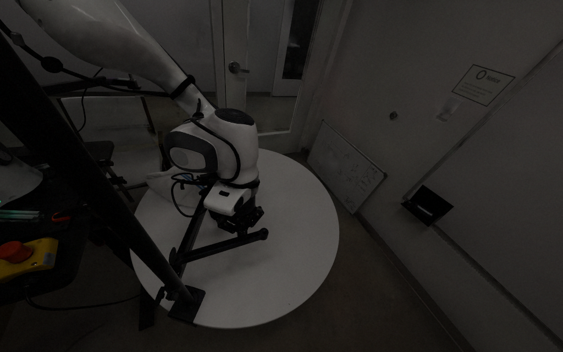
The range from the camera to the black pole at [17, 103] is 11.9 cm.
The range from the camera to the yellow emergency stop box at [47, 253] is 43.8 cm.
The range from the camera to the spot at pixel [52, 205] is 55.2 cm.
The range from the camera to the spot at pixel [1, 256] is 37.8 cm.
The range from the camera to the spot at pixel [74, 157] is 15.7 cm.
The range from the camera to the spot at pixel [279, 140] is 215.6 cm.
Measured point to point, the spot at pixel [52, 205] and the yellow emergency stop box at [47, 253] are 19.8 cm apart.
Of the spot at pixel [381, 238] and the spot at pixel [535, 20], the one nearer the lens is the spot at pixel [535, 20].
